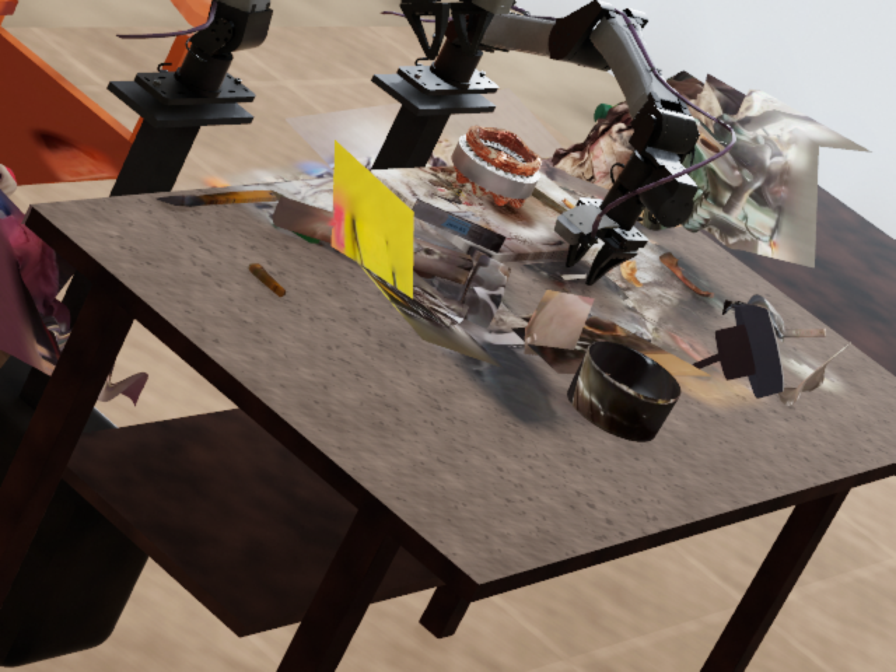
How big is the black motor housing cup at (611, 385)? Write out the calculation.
Actual size ≈ 13.4 cm
Edges: (578, 369), (669, 415)
Size in the image = √((669 - 578)² + (415 - 369)²) = 102 px
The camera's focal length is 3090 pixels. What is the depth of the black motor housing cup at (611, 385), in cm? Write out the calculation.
Depth = focal length × actual size / size in the image = 3090 × 13.4 / 102 = 405.9 cm
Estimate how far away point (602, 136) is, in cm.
480.4
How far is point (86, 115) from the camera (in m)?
5.260
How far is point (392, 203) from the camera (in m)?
4.074
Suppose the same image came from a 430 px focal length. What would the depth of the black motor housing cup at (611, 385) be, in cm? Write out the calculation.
Depth = focal length × actual size / size in the image = 430 × 13.4 / 102 = 56.5 cm
